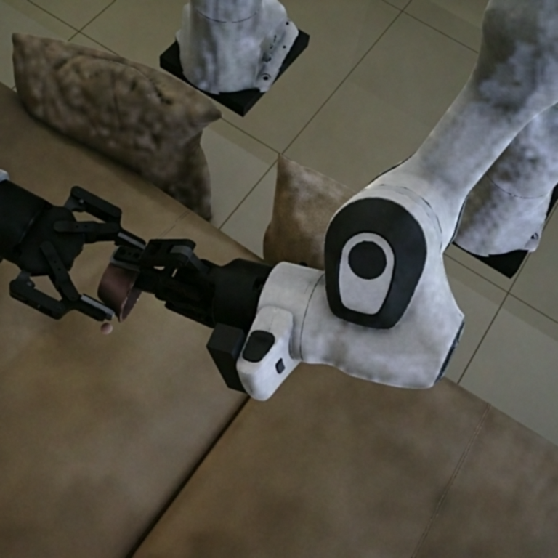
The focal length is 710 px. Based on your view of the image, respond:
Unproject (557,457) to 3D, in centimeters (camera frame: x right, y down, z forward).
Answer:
(39.8, 25.5, 101.4)

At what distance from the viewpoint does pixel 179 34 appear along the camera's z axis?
1.198 m

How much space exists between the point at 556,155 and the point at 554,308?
0.751 m

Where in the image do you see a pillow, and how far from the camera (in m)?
(95,87), 1.095 m

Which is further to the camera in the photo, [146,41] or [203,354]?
[146,41]

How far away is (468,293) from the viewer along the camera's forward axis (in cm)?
155.4

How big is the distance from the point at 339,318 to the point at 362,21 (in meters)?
1.464

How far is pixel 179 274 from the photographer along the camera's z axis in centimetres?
69.3

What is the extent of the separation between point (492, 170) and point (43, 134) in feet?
2.327

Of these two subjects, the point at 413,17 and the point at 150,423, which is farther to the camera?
the point at 413,17

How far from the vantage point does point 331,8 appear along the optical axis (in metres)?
1.894

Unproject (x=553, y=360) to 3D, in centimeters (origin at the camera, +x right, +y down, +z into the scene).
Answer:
(58.2, 17.2, 150.7)

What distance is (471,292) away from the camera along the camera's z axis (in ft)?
5.108

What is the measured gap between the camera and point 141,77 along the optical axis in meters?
1.068

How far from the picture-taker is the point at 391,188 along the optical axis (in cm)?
60.9

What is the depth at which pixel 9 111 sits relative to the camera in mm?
1170

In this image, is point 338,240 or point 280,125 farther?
point 280,125

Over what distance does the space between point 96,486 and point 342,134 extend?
1076 mm
